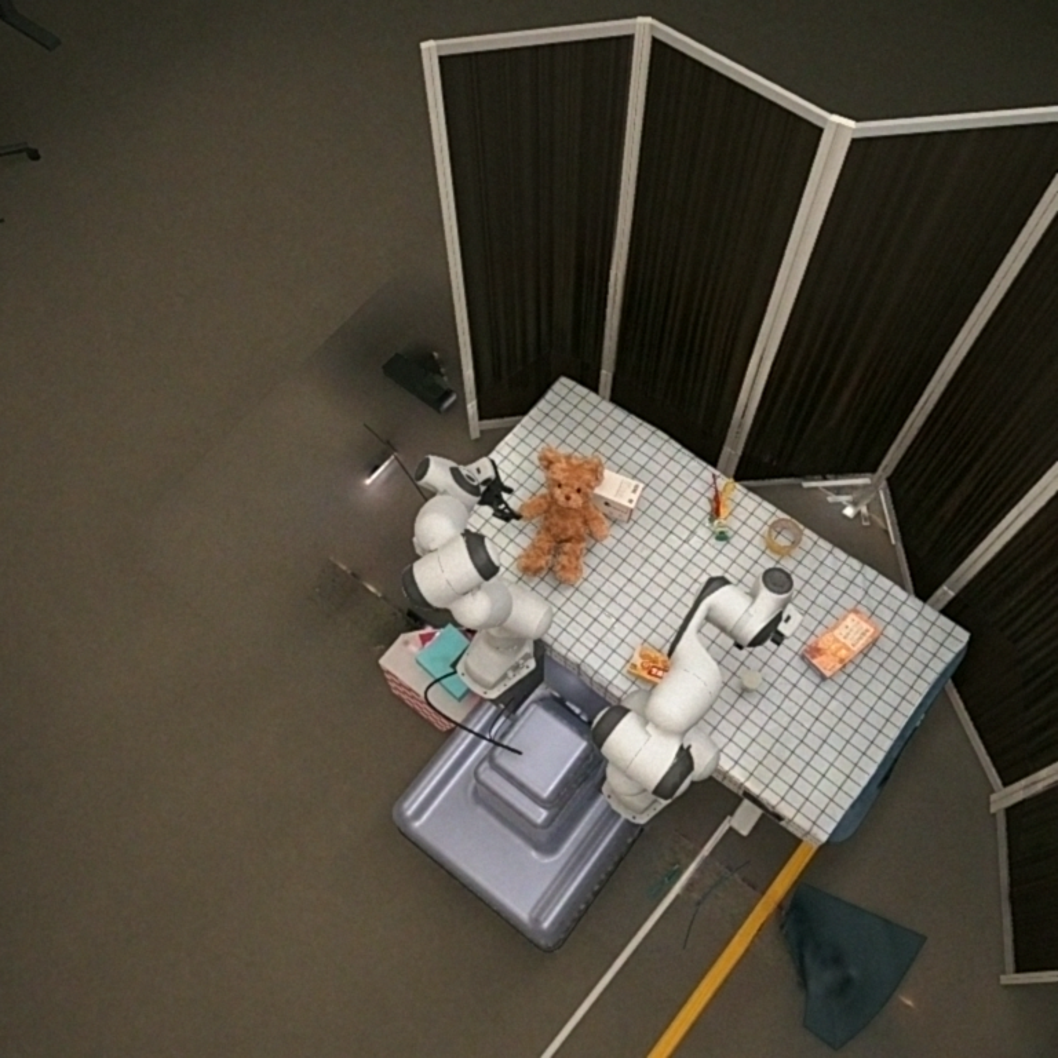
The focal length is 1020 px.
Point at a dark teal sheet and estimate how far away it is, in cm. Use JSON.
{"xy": [858, 965], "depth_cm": 305.1}
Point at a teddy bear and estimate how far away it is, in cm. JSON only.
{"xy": [572, 484], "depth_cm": 275.9}
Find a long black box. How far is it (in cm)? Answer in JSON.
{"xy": [411, 372], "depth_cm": 397.1}
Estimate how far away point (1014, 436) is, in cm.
272.0
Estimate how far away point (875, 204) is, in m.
2.420
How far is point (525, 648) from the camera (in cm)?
266.5
